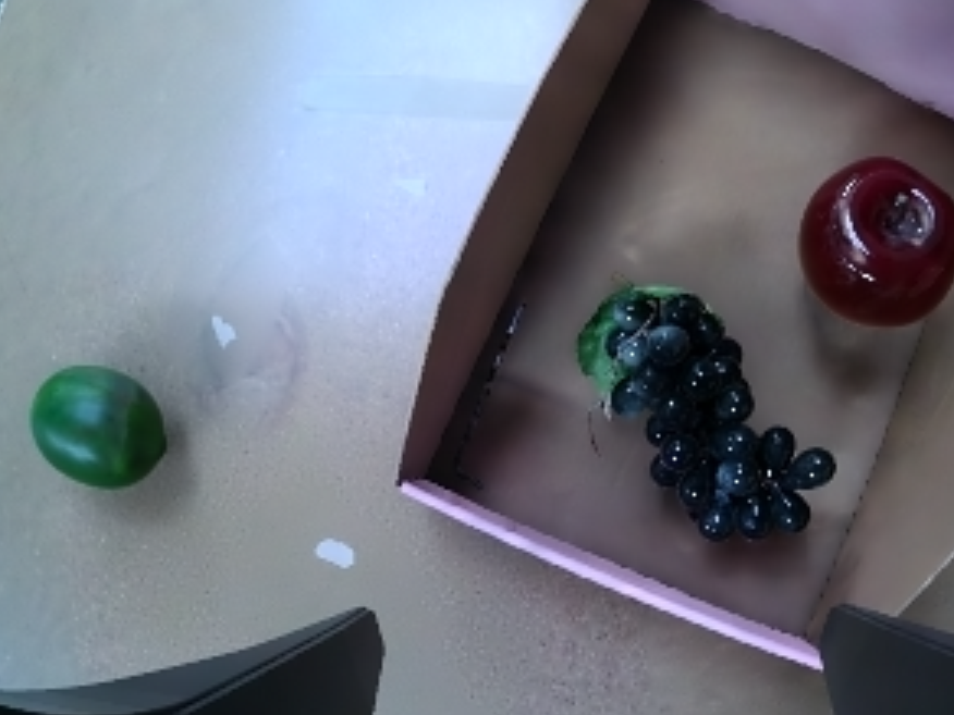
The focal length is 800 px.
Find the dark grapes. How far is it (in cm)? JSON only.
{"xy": [658, 344], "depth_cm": 32.4}
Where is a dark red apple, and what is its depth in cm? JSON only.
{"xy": [916, 239], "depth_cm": 31.1}
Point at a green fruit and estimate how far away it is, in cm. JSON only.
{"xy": [66, 429], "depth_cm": 32.4}
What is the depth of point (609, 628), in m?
0.38
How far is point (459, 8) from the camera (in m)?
0.41
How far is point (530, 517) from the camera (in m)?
0.38
